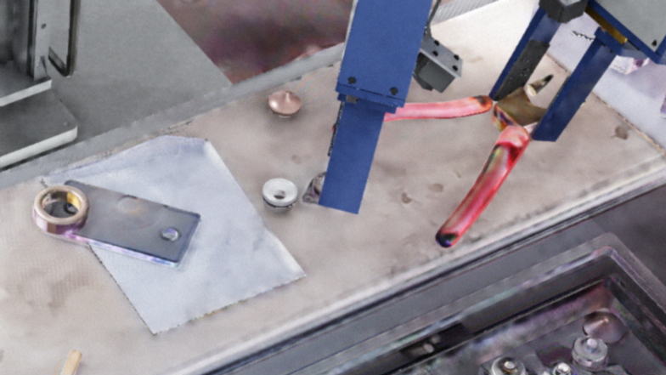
**Question:** What width must the gripper clear to close on the copper ring @ (45, 222)? Answer in a sentence.
**Answer:** The true width of the copper ring @ (45, 222) is 0.04 m.

